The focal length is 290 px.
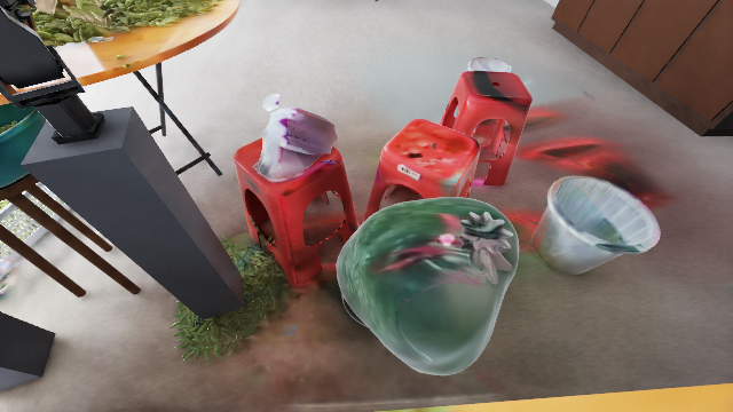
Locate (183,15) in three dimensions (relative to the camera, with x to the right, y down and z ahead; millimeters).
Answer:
(-586, -612, 916)

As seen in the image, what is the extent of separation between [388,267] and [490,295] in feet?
0.67

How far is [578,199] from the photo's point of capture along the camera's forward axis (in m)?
1.24

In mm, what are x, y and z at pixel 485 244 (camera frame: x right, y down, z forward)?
(226, 73, 545)

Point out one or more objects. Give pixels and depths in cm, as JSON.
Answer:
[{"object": "round plastic container", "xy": [584, 243], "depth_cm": 102.0}, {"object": "red stool", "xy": [265, 193], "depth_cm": 86.0}, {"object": "white plastic bag", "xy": [290, 131], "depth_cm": 83.3}, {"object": "rounded green container", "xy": [440, 275], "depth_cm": 55.1}]

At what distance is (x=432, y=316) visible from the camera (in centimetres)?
52.1

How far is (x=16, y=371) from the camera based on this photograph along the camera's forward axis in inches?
32.83

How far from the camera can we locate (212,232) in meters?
0.89

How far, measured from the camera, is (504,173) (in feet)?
4.84

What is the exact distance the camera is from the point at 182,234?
26.72 inches

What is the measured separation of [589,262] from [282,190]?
1156 millimetres

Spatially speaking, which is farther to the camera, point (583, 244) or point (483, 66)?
point (483, 66)

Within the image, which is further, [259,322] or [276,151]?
[259,322]

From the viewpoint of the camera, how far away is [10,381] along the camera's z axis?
0.86 meters

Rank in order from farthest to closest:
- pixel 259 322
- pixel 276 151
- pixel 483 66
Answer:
pixel 483 66 → pixel 259 322 → pixel 276 151

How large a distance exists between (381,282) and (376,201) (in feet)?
1.86

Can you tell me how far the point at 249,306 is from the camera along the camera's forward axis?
1044 mm

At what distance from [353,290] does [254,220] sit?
76.1 centimetres
